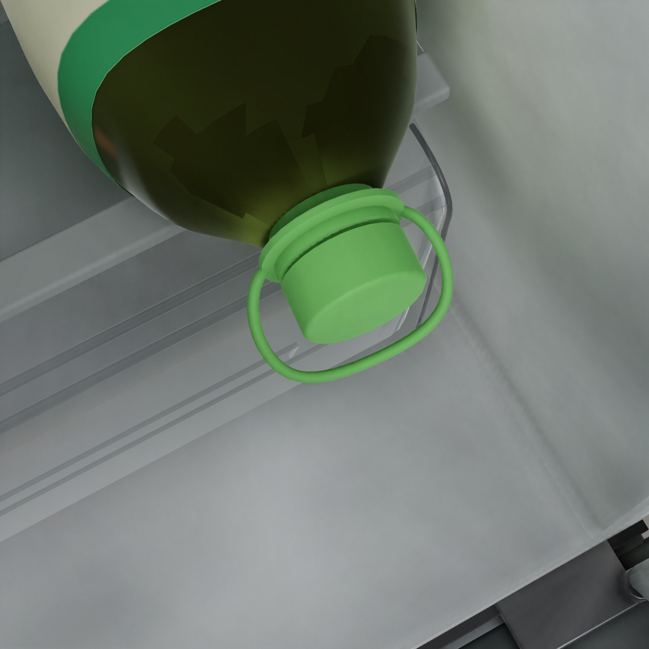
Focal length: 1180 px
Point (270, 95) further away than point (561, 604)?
No

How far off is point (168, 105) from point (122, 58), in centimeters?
They're about 1.4 cm apart.

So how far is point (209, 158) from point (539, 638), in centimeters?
I get 29.7 cm.

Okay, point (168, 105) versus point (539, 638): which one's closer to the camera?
Should be point (168, 105).

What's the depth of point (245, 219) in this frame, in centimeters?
Point (245, 219) sits about 28.6 cm away.

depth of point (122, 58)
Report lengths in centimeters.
I'd say 26.5 cm.

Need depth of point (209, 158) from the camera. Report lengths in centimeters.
27.4 cm from the camera.

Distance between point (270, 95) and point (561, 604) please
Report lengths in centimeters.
Approximately 30.4 cm.

